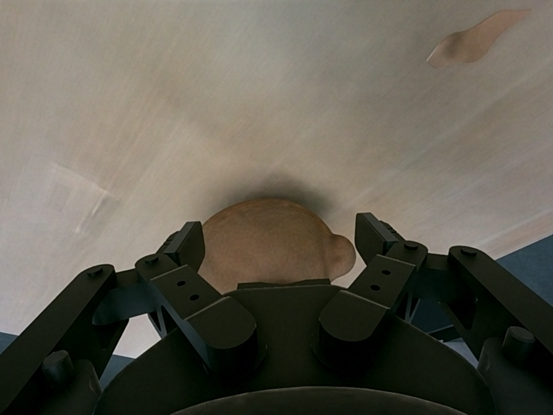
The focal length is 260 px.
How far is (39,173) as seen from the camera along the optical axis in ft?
0.812

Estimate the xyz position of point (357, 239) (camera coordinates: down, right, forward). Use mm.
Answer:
(18, 45, 146)

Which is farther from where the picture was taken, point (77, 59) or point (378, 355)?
point (77, 59)

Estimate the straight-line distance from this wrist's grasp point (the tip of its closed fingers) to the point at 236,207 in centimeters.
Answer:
8.9

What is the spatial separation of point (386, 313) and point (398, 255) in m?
0.041

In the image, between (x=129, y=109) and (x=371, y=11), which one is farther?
(x=129, y=109)

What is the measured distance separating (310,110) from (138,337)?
0.522 metres

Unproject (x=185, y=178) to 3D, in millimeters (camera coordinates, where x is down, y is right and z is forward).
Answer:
(-29, -88, 257)

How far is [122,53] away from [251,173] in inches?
5.23

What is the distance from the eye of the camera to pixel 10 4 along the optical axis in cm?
16.4

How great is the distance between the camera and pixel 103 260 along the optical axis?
1.114ft

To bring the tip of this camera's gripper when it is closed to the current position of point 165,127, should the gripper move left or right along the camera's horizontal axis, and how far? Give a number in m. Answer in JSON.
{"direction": "left", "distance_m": 0.094}

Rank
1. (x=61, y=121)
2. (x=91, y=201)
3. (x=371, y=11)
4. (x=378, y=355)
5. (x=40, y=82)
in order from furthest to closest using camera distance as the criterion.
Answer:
(x=91, y=201) → (x=61, y=121) → (x=40, y=82) → (x=371, y=11) → (x=378, y=355)

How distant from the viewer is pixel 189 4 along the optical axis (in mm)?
167

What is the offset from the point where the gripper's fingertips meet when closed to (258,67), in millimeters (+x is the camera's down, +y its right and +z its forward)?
(-114, -14, 38)

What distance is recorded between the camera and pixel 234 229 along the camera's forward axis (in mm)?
212

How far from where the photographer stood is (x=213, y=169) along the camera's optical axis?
0.251m

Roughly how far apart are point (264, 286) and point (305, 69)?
0.554 feet

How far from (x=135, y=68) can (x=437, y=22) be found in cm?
21.2

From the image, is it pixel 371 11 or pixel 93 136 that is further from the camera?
pixel 93 136

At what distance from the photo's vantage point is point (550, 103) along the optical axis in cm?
22.0

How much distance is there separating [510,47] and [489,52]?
1.4cm

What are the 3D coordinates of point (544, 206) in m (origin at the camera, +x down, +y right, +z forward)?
(-0.001, 0.307, 0.303)

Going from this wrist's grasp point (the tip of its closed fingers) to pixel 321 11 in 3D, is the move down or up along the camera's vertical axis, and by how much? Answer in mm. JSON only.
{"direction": "up", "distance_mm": 139}

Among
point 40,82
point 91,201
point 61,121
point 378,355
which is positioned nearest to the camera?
point 378,355

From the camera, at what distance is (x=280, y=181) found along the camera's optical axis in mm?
264

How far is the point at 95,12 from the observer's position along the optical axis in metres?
0.168
